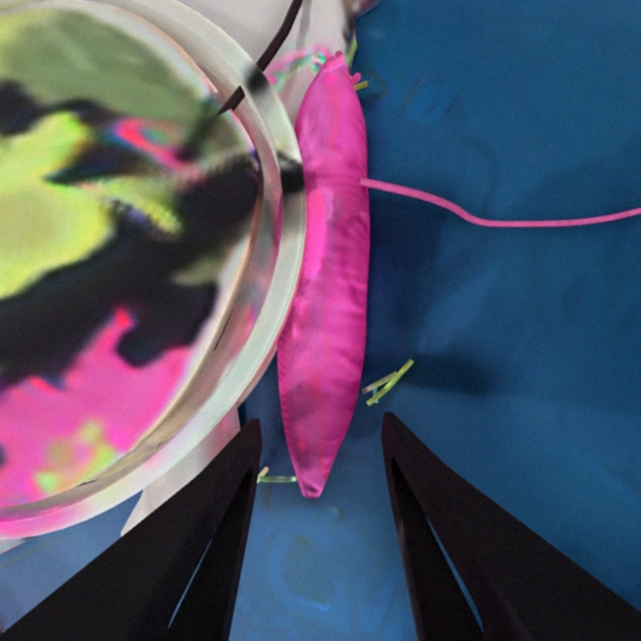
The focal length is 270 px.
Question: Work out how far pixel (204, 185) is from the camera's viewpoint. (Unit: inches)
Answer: That's 3.2 in.

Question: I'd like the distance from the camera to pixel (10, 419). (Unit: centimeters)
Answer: 9.8 cm, roughly.

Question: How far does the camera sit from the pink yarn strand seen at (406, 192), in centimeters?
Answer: Looks like 9.5 cm.

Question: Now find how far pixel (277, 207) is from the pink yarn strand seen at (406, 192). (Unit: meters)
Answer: About 0.051 m apart.

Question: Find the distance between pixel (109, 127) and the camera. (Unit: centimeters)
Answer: I'd say 9.8 cm.

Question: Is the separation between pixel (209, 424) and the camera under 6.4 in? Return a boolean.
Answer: true

